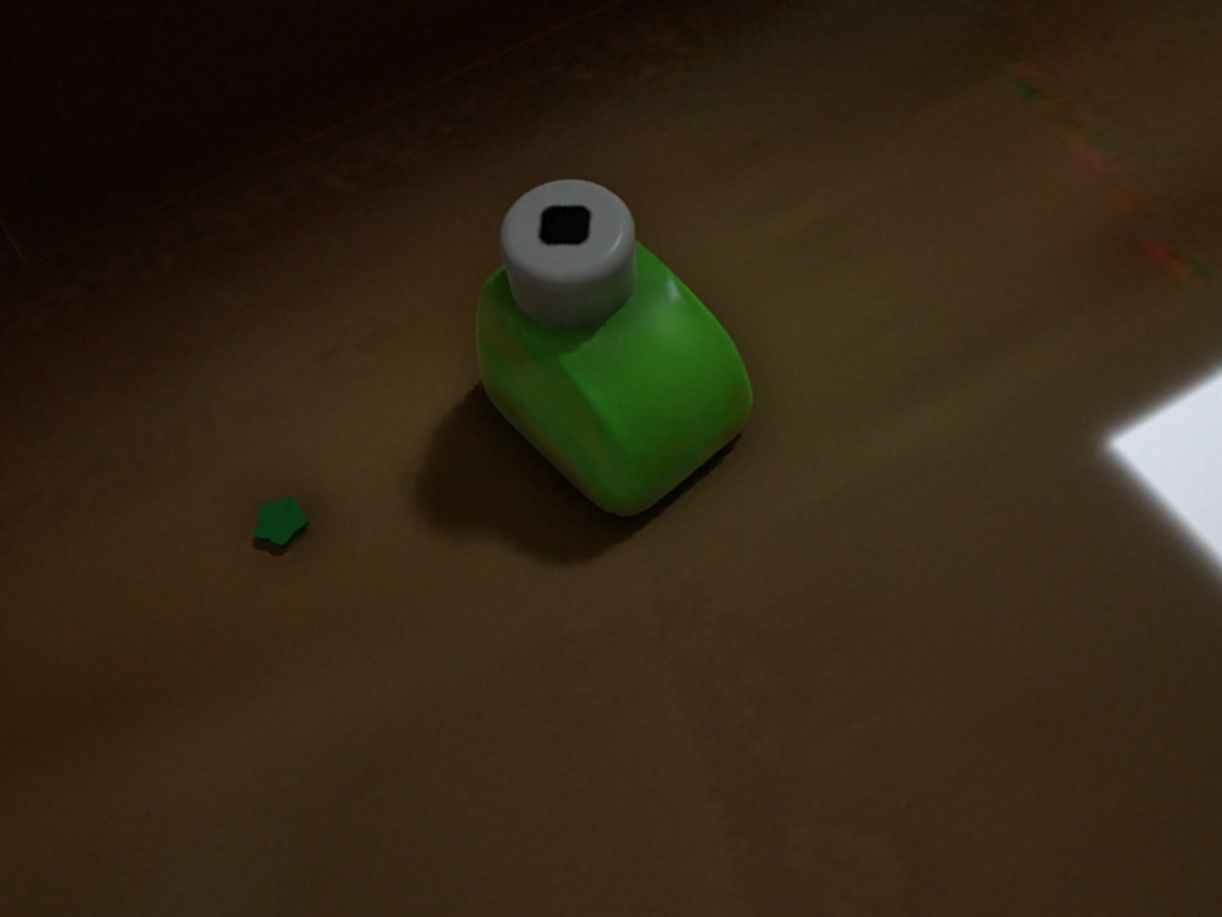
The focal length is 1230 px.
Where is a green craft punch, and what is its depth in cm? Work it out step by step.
Position in the image: (657, 354)
Edge pixels: (499, 229), (692, 471)
Span in pixels = √((692 − 499)² + (471 − 229)²) = 310 px
Actual span ≈ 3.8 cm
Depth = focal length × actual span ÷ span in pixels = 1230 × 3.8 ÷ 310 = 15.1 cm
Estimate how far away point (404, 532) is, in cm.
15.7
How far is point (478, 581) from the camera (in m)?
0.153
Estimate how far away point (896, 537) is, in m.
0.151
